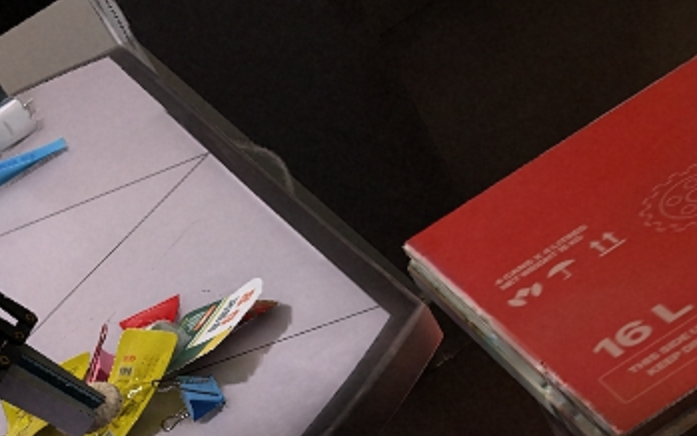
| closest to lens, the surface at <32, 277> or the red box at <650, 191> | the red box at <650, 191> |
| the blue binder clip at <208, 395> observed depth | 106.5 cm |
| distance the blue binder clip at <208, 395> to the surface at <632, 203> | 37.0 cm |
| distance camera to the surface at <674, 289> | 106.1 cm |
| camera depth of the surface at <690, 187> | 116.6 cm |
| camera-to-surface at <184, 377> distance | 108.7 cm |
| distance from camera to the surface at <40, 235> | 149.4 cm |
| depth to the surface at <632, 203> | 118.7 cm |
